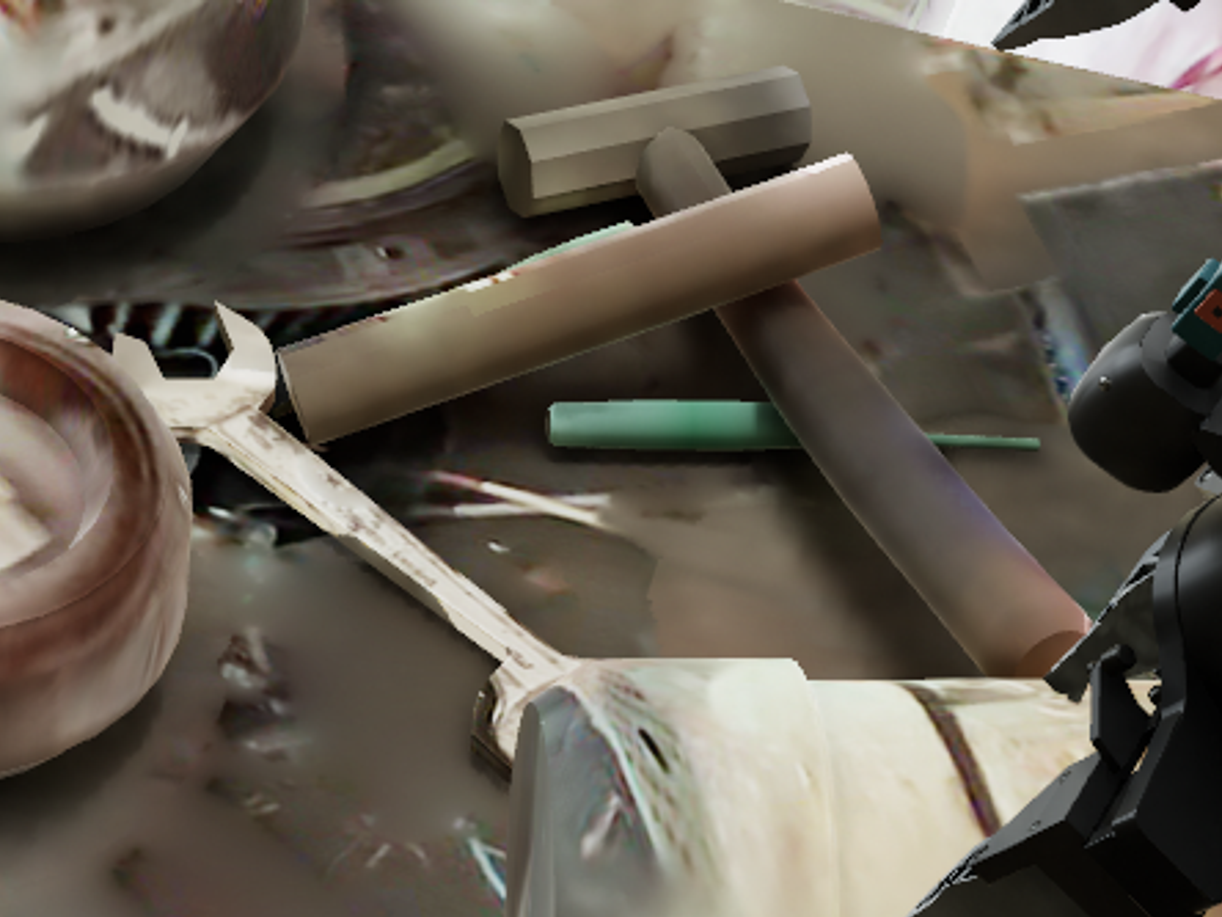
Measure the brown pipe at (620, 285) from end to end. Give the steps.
Actual size ≈ 19.8 cm
Opposite edges: (292, 399), (871, 199)
Size in pixels = √((871 − 292)² + (399 − 199)²) = 613 px
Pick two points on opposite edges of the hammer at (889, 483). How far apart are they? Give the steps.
Actual size ≈ 3.3 cm
Opposite edges: (854, 514), (933, 446)
Size in pixels = √((933 − 854)² + (514 − 446)²) = 104 px
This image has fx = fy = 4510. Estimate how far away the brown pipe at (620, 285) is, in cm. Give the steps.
Distance = focal length × actual size ÷ size in pixels = 4510 × 19.8 ÷ 613 = 145.7 cm
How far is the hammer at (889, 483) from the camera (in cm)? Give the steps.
Distance = focal length × actual size ÷ size in pixels = 4510 × 3.3 ÷ 104 = 143.1 cm
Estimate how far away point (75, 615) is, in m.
1.29
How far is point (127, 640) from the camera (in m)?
1.31
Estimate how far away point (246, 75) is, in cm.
149.0
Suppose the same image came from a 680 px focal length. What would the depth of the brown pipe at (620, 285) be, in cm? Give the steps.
Distance = focal length × actual size ÷ size in pixels = 680 × 19.8 ÷ 613 = 22.0 cm
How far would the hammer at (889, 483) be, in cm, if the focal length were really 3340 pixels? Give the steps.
Distance = focal length × actual size ÷ size in pixels = 3340 × 3.3 ÷ 104 = 106.0 cm
